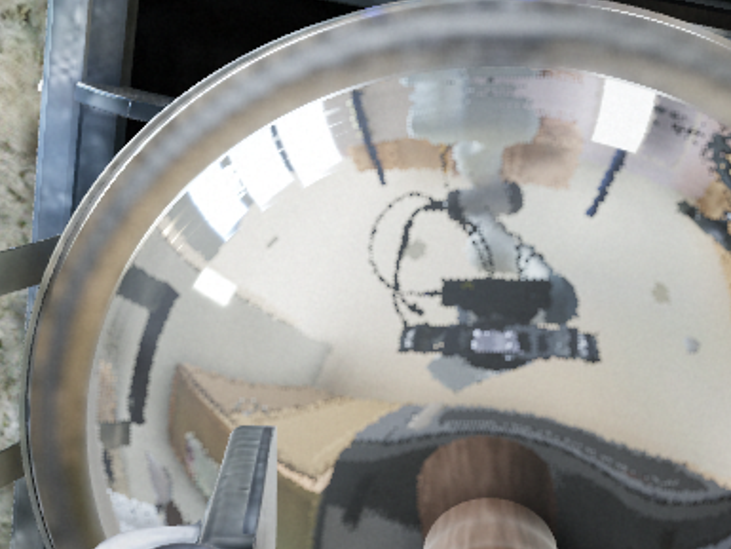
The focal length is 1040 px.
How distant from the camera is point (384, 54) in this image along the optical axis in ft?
0.858

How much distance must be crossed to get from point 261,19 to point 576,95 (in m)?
0.149

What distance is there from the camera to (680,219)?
25.1 cm

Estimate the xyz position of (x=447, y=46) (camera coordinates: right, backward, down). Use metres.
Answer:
(0.020, -0.260, -0.057)

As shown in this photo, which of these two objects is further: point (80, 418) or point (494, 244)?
point (80, 418)

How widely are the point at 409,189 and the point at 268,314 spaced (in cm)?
4.7

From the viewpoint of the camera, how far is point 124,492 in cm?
29.8

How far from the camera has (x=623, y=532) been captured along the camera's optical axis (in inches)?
10.17

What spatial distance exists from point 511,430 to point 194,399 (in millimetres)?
83

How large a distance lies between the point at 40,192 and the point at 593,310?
8.14 inches

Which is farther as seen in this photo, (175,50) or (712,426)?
(175,50)

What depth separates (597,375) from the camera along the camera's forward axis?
248mm

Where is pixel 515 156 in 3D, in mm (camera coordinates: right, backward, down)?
(36, -251, -28)

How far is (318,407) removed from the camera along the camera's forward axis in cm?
25.8

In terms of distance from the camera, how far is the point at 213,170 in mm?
274

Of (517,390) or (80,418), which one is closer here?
(517,390)

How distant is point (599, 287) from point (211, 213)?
3.94 inches

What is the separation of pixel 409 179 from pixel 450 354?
0.142 feet

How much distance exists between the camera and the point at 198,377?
0.271 meters

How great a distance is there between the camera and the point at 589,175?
0.822ft

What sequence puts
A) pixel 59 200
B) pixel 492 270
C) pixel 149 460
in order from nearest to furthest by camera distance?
pixel 492 270
pixel 149 460
pixel 59 200

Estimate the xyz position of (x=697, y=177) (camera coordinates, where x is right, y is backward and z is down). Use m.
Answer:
(0.081, -0.254, -0.024)

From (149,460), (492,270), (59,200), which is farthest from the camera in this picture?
(59,200)
